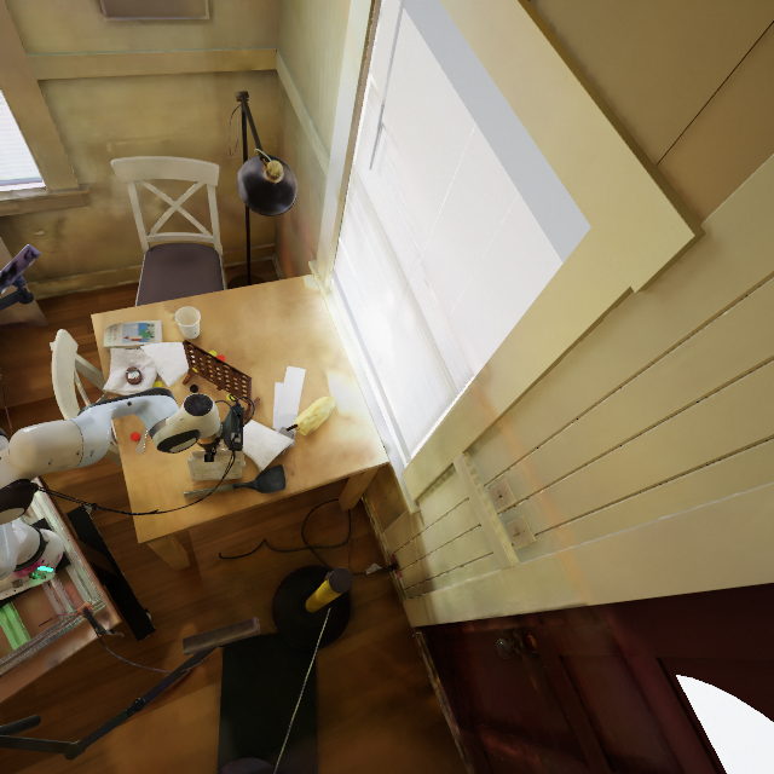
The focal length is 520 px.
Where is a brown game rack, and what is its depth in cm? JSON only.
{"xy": [213, 360], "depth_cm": 173.3}
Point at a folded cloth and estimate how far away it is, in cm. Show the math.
Position in the image: (123, 357)
Opposite edges: (110, 371), (156, 371)
Span in pixels = 156 − 110 = 46 px
Physical span ≈ 15.9 cm
Distance = focal length × physical span ÷ span in pixels = 520 × 15.9 ÷ 46 = 179.7 cm
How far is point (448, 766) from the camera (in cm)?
219.8
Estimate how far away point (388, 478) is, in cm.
220.9
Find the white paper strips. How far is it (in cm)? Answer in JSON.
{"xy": [295, 380], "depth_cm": 202.6}
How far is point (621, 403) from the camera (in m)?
0.89
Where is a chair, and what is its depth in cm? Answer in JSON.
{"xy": [162, 279], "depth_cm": 240.0}
